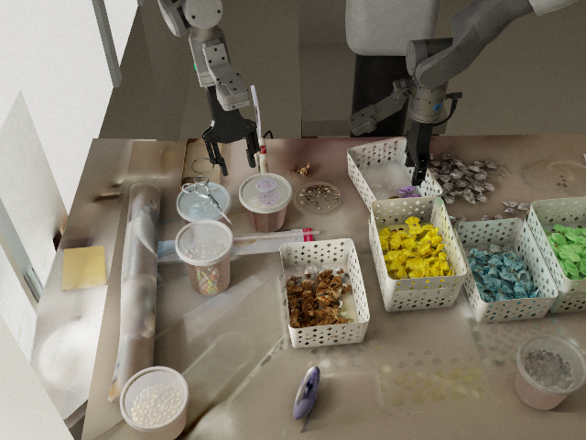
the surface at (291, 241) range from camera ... 121.8 cm
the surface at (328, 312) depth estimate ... 108.3 cm
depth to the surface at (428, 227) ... 116.3 cm
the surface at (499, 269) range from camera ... 114.9 cm
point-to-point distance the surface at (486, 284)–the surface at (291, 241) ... 36.2 cm
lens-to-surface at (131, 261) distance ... 113.3 cm
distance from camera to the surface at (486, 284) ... 112.5 cm
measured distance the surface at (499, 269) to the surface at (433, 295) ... 15.7 cm
